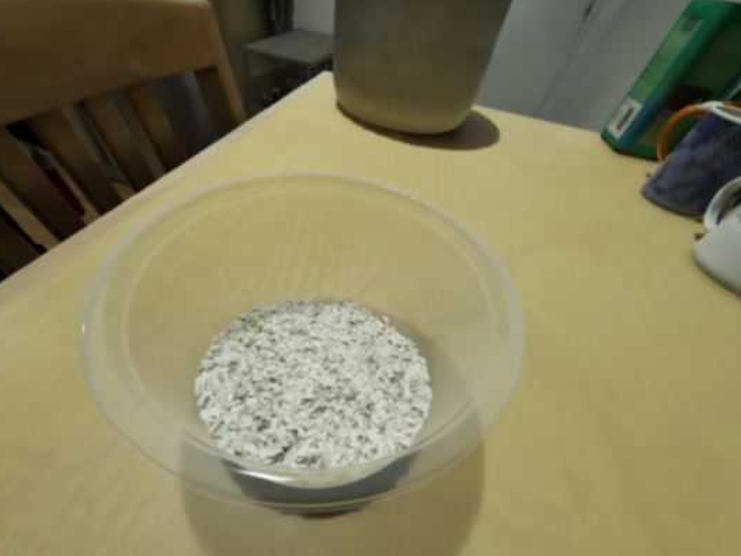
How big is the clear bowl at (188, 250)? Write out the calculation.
Actual size ≈ 12.1 cm
Opposite edges: (78, 341), (524, 341)
Apparent size = 524 − 78 = 446 px
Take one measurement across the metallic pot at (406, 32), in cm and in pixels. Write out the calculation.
Actual size ≈ 20.3 cm
Opposite edges: (332, 54), (492, 54)
Apparent size = 492 − 332 = 160 px
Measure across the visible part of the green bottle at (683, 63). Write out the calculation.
Actual size ≈ 11.1 cm
Opposite edges: (661, 44), (721, 97)
Apparent size = √((721 − 661)² + (97 − 44)²) = 80 px
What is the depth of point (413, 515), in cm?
12.3
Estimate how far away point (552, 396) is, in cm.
16.8
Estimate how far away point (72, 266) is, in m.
0.18
